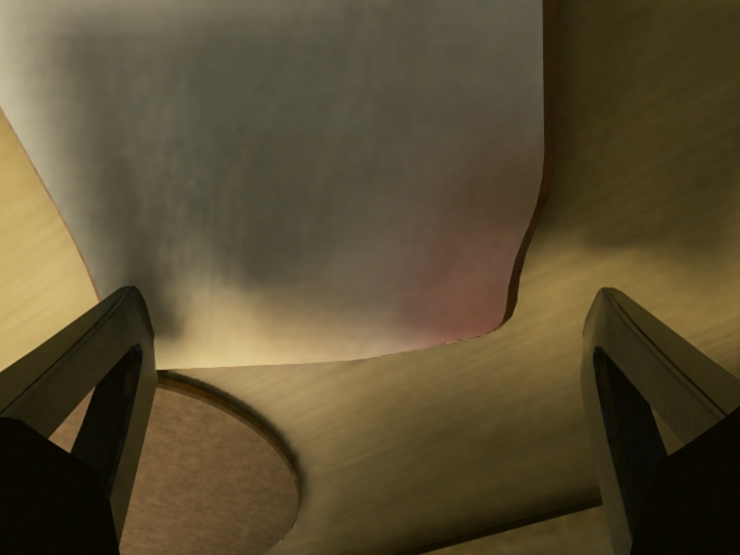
> Estimate depth: the spot at pixel <176, 242>. (Unit: cm) Digits only.
11
> Please report the distance between the lens and the spot at pixel <538, 59>. (Unit: cm) Digits only.
9
> the camera and the spot at pixel <465, 40> less than 10 cm apart? Reply YES or NO.
YES.
> Which is farther out, the spot at pixel <276, 141> or the spot at pixel <412, 418>?
spot at pixel <412, 418>
> How far are the spot at pixel <276, 141> and the spot at pixel <176, 242> from each other, in cm? Digits only.
3
> How far away does the spot at pixel <55, 270> sit from the point where this was shot, in cm? Digits only.
14
